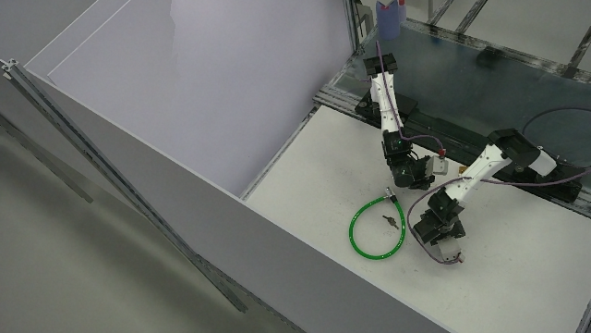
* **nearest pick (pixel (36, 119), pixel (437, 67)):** Pixel (36, 119)
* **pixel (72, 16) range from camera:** 8 feet
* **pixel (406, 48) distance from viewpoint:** 7 feet
